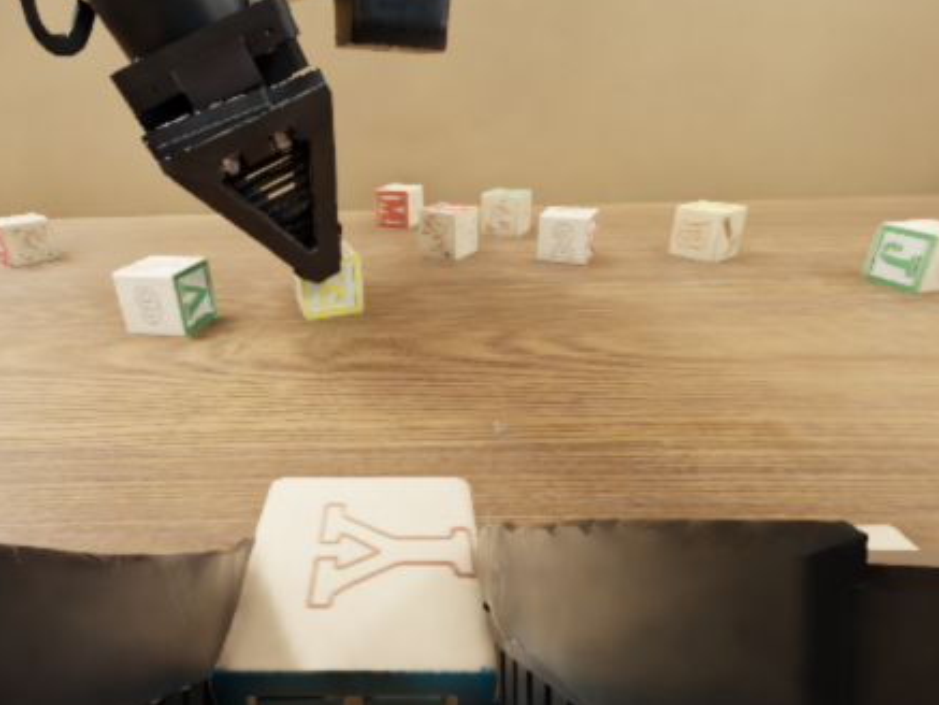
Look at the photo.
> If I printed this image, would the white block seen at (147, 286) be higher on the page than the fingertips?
Yes.
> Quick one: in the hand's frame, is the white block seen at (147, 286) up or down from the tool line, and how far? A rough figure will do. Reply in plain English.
The TCP, moving up or down in the end effector's frame to center on the white block seen at (147, 286), needs to go 6 cm up.
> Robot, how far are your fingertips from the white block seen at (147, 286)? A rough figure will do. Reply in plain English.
The white block seen at (147, 286) is located 21 cm from the end effector's fingertips.
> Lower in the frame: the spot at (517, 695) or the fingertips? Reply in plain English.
In the frame, the spot at (517, 695) appears lower than the fingertips.
